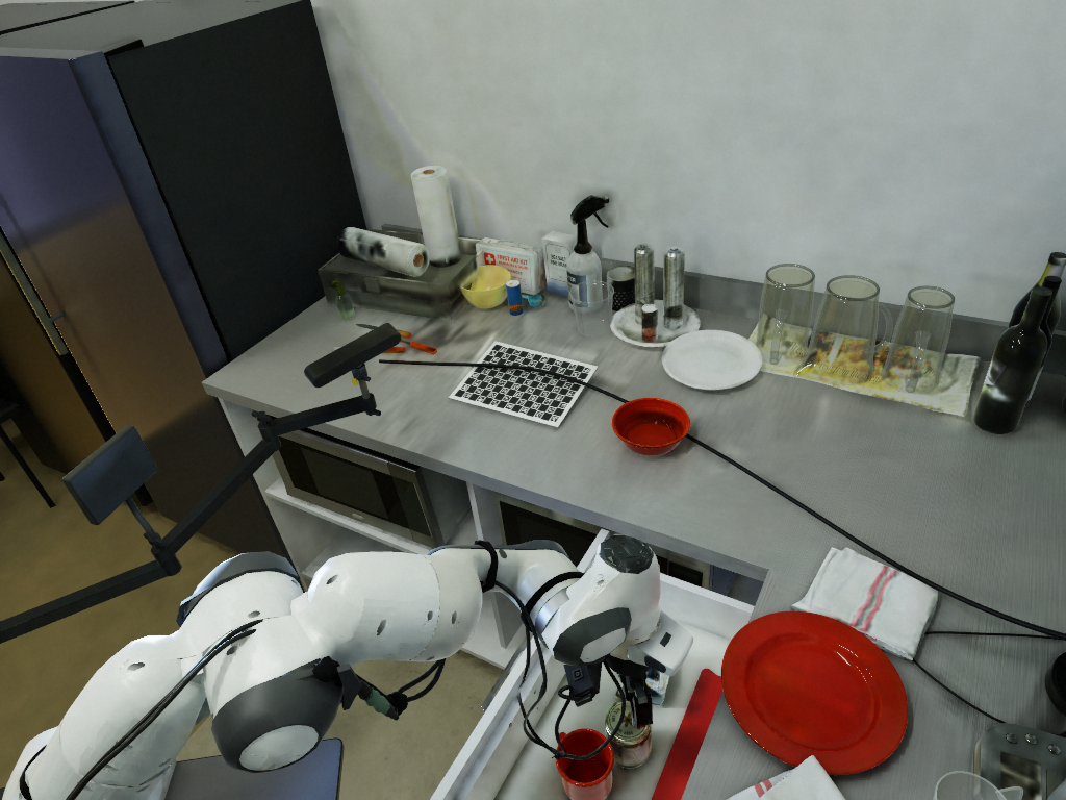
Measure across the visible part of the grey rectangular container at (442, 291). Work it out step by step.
Physical size ≈ 46.0 cm
Opposite edges: (326, 287), (478, 267)
Apparent size = √((478 - 326)² + (287 - 267)²) = 153 px
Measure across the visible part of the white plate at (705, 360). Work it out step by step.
Physical size ≈ 23.1 cm
Opposite edges: (662, 360), (761, 360)
Apparent size = 761 - 662 = 99 px
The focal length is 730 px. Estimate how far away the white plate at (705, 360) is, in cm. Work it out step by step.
Distance from the camera = focal length × physical size / apparent size = 730 × 23.1 / 99 = 170.3 cm
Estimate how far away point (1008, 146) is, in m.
1.424
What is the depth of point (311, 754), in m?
1.202
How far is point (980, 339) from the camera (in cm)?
164.2
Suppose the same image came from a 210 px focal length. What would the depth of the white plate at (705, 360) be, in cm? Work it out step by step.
Distance from the camera = focal length × physical size / apparent size = 210 × 23.1 / 99 = 49.0 cm
